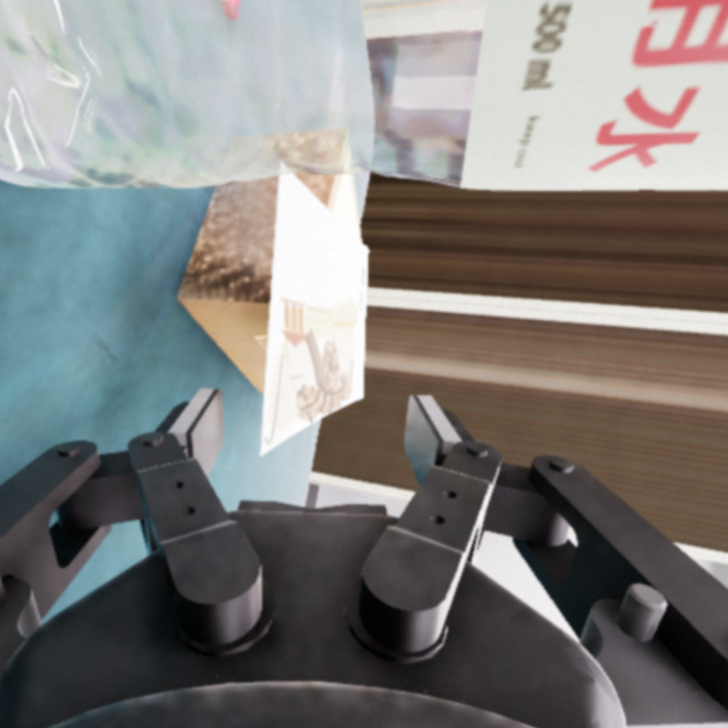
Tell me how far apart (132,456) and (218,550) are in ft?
0.161

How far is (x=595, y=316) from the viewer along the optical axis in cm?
96.1

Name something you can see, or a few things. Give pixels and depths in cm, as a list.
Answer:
- white picture card (300, 293): 16.0 cm

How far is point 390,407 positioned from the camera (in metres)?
1.112

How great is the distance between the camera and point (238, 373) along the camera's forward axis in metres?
0.245

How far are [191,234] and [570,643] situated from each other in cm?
19.0

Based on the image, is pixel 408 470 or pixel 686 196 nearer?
pixel 686 196

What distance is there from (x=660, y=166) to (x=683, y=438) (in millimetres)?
1147

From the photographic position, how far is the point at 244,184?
0.198 m

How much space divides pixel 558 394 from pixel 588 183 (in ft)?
3.383

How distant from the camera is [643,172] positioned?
0.250 ft

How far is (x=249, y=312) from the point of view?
0.588 feet

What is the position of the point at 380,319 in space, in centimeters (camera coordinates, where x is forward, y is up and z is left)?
(104.8, 10.0, -2.5)

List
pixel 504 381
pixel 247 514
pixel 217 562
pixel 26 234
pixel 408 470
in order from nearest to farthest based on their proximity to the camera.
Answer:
pixel 217 562, pixel 247 514, pixel 26 234, pixel 504 381, pixel 408 470

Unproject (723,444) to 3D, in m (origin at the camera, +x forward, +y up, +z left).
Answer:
(1.000, -0.181, -0.746)

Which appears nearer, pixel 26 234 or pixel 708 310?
pixel 26 234

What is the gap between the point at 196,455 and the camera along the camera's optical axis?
11.4 centimetres

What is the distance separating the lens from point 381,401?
1112 mm
